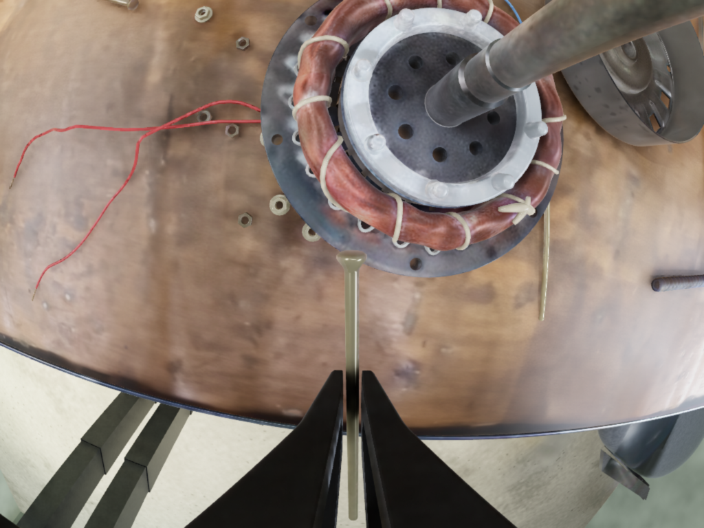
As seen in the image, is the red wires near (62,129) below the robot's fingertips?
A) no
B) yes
A
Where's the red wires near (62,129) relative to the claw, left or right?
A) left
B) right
A
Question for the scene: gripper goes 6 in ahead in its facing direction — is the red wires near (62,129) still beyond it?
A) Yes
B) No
B
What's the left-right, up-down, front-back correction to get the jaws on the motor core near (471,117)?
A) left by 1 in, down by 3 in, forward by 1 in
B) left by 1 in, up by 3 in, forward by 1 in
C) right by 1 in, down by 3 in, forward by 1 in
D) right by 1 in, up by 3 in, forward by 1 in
D
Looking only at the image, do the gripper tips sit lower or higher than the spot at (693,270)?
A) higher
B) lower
B
